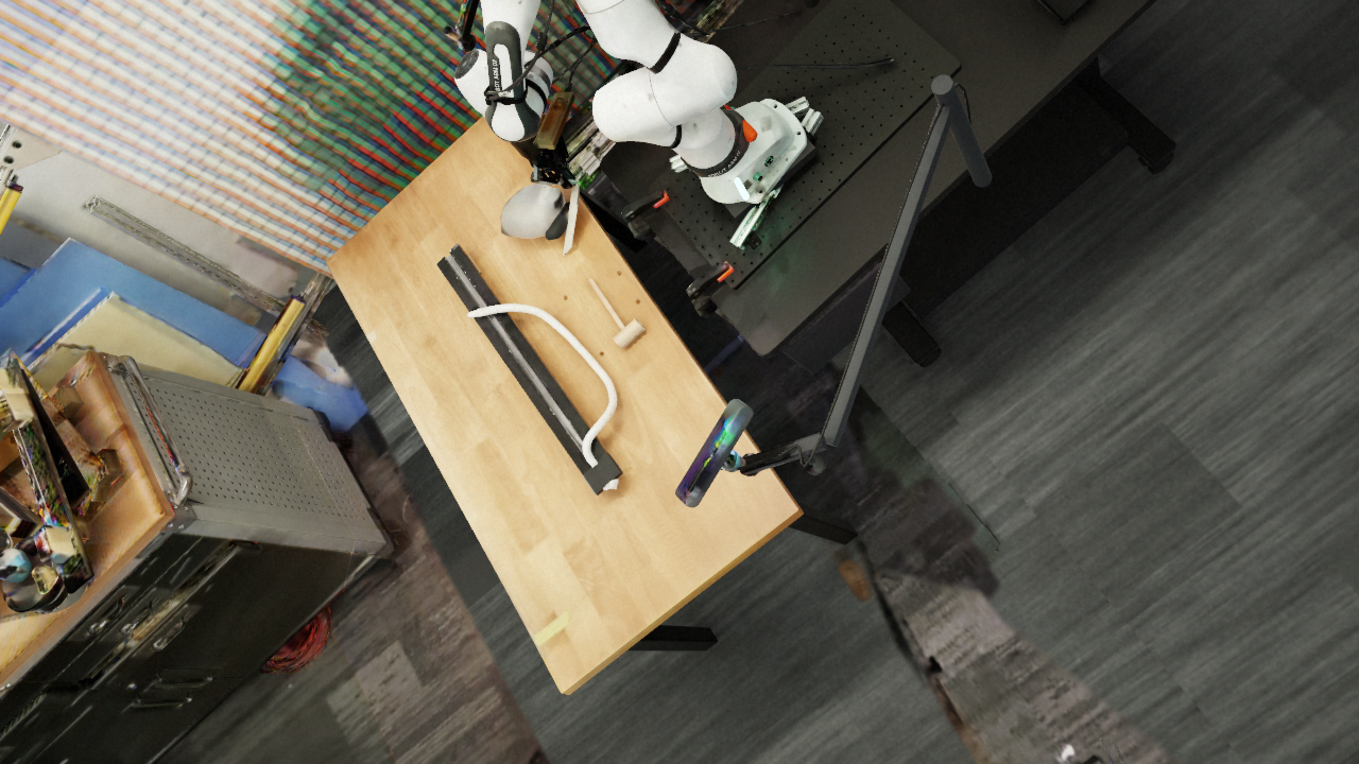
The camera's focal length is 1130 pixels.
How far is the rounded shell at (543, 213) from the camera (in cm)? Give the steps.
Actual size ≈ 15.5 cm
Endpoints: (503, 208), (575, 218)
Size in the image = √((575 − 503)² + (218 − 208)²) = 73 px
Depth = focal length × actual size / size in the image = 1130 × 15.5 / 73 = 239.9 cm
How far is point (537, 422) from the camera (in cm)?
236.7
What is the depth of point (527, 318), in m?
2.43
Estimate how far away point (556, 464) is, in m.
2.33
